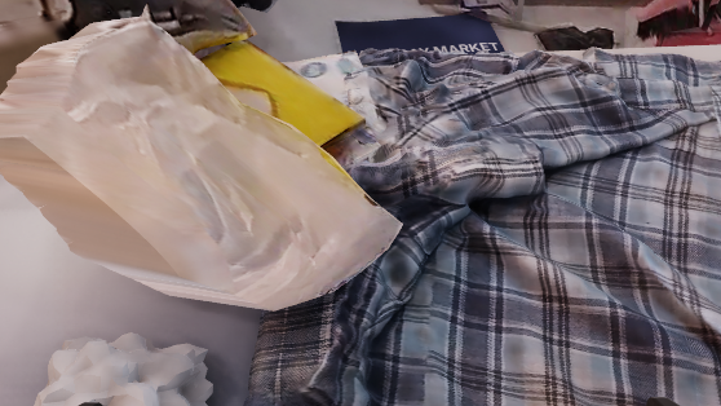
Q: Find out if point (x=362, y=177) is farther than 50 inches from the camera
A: nope
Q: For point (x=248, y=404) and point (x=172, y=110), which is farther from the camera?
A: Point (x=172, y=110) is the farther one.
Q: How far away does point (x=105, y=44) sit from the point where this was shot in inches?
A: It's 19.0 inches away.
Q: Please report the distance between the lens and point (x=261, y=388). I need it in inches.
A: Close to 15.7 inches.
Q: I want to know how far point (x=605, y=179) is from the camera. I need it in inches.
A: Close to 21.0 inches.
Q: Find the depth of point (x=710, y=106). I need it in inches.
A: About 23.2 inches.
